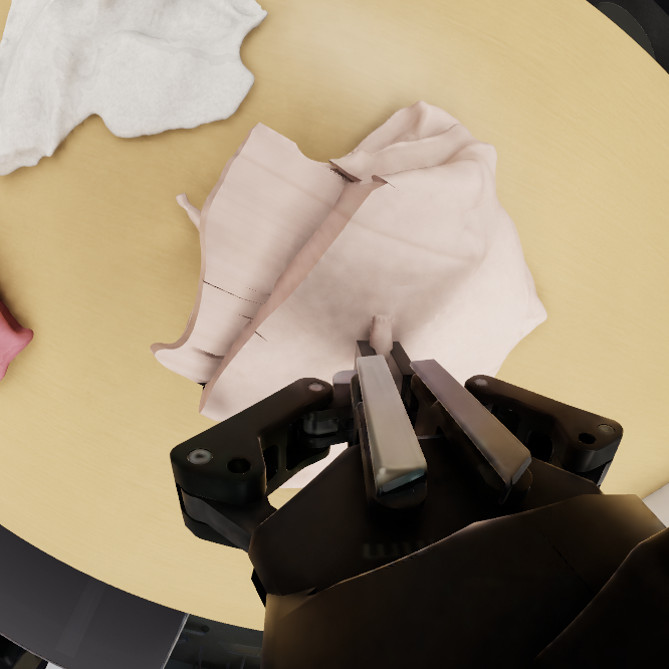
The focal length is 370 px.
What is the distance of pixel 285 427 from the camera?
0.342 ft

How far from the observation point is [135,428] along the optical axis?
311 millimetres

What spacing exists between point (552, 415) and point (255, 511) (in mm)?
89

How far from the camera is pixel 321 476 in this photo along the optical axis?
0.084m

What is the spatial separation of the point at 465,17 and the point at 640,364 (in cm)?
41.5

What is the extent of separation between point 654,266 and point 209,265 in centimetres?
44.0

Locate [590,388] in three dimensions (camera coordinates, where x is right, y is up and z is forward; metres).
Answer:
(0.278, -0.070, 0.341)

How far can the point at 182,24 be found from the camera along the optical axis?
0.194 m

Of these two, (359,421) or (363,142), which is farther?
(363,142)

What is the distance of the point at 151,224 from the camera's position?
0.823ft

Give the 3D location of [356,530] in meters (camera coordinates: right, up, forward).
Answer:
(0.005, -0.039, 0.067)

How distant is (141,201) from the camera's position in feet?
0.800

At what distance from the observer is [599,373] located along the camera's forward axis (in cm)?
33.6

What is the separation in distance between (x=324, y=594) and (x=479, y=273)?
167 millimetres

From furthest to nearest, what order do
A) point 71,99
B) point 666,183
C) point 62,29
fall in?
point 666,183, point 71,99, point 62,29

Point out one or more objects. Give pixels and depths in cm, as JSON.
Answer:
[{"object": "white grey towel", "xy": [144, 66], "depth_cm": 19.3}]

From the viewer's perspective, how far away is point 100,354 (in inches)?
11.18

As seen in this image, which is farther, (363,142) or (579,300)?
(579,300)
